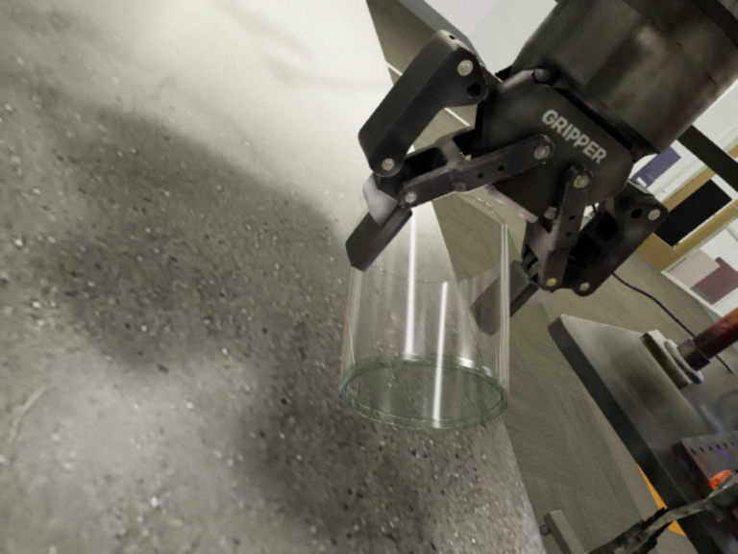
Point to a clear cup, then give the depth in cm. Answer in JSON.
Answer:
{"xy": [443, 308], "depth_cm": 25.1}

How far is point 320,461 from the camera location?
28.5 cm

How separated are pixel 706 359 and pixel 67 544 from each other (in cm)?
68.0

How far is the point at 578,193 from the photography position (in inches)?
10.52

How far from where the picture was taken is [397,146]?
0.795ft

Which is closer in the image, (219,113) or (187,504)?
(187,504)

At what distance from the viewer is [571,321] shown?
587 millimetres

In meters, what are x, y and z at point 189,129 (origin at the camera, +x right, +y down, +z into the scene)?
(-0.120, -0.099, 0.409)

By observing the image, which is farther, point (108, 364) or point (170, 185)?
point (170, 185)

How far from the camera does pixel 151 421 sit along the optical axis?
24.1cm

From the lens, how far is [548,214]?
279 millimetres

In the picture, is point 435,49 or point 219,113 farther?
point 219,113

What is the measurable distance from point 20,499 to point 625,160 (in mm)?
265

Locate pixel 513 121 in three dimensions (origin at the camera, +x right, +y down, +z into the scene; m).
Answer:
(0.059, -0.063, 0.248)

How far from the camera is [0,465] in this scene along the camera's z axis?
0.640 feet

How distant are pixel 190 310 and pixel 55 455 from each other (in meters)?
0.101

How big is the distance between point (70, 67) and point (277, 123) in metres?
0.173

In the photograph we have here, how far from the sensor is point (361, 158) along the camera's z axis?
22.67 inches
